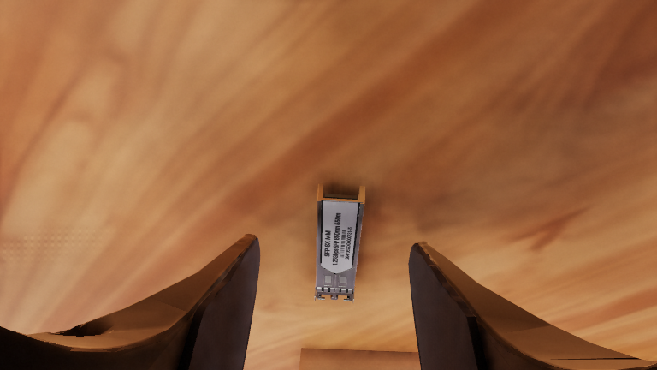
Range to the point at (438, 285)?
A. 6.7 inches
B. 4.3 inches
C. 2.8 inches
D. 10.3 inches
B
Range to the transceiver module at (331, 247)?
A. 1.8 inches
B. 6.0 inches
C. 3.3 inches
D. 1.0 inches
B
Range to the point at (329, 132)?
A. 23.0 inches
B. 10.7 inches
C. 5.0 inches
D. 49.3 inches
C
Range to the point at (106, 79)?
A. 4.6 inches
B. 7.3 inches
A
Range to the point at (416, 97)?
A. 4.6 inches
B. 2.1 inches
C. 0.5 inches
D. 1.0 inches
A
Range to the point at (654, 50)?
A. 8.2 inches
B. 4.1 inches
C. 2.0 inches
B
What is the distance between the camera and the point at (116, 182)?
A. 2.8 inches
B. 5.8 inches
B
